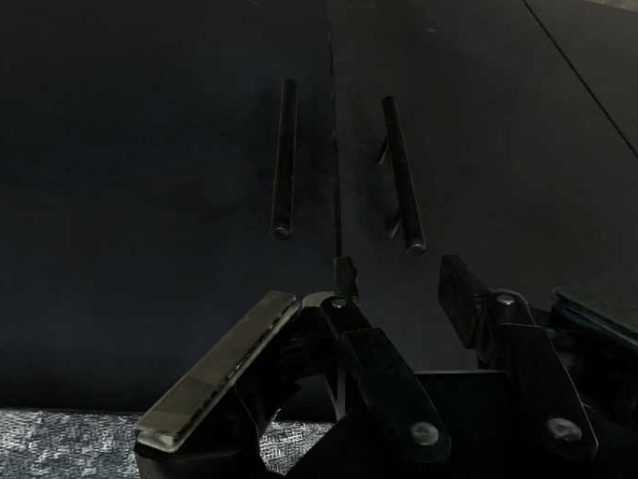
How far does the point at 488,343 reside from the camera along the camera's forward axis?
0.129 m

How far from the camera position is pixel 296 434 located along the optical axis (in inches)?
6.98

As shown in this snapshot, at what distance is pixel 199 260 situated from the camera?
0.244m

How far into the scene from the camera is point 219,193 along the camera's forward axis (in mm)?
282

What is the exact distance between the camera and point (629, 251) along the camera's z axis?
319 mm

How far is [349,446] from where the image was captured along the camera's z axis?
0.079 m

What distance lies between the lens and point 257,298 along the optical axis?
0.768 feet

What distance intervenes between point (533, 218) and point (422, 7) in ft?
1.256

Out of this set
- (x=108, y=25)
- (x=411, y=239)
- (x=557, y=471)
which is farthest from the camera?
(x=108, y=25)

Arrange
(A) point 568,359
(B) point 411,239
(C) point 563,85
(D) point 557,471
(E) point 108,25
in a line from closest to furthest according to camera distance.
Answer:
(D) point 557,471 < (A) point 568,359 < (B) point 411,239 < (E) point 108,25 < (C) point 563,85

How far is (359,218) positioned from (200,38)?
259mm

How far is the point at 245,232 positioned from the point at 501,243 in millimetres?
184

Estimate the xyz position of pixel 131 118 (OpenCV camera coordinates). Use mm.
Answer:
(-141, -90, 317)

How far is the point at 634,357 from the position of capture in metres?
0.102

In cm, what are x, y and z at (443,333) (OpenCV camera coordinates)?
(7.4, 5.7, 24.0)

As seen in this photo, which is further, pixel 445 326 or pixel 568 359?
pixel 445 326

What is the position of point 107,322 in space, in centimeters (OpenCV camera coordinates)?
(-10.9, 4.3, 21.0)

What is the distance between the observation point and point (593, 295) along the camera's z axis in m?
0.120

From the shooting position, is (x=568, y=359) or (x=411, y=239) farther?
(x=411, y=239)

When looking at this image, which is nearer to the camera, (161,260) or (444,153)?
(161,260)

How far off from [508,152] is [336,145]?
16.4 centimetres

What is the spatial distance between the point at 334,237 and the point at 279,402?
16.4 cm

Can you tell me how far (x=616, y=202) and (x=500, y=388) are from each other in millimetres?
350
